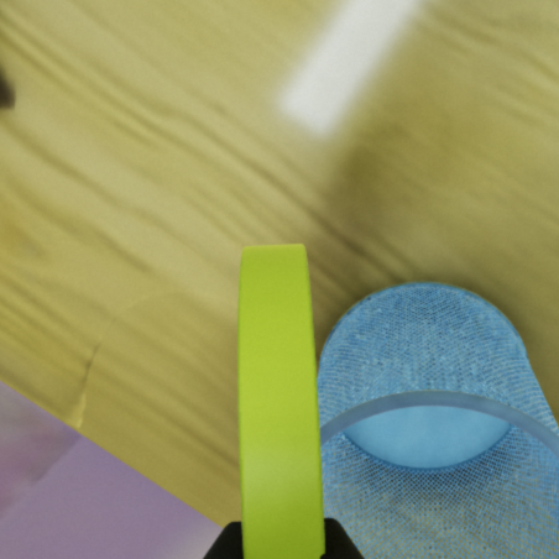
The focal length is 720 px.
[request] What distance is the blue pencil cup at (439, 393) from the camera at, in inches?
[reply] roughly 7.2 inches
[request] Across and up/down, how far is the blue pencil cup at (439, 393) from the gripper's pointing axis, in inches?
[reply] 1.6 inches right and 0.6 inches down
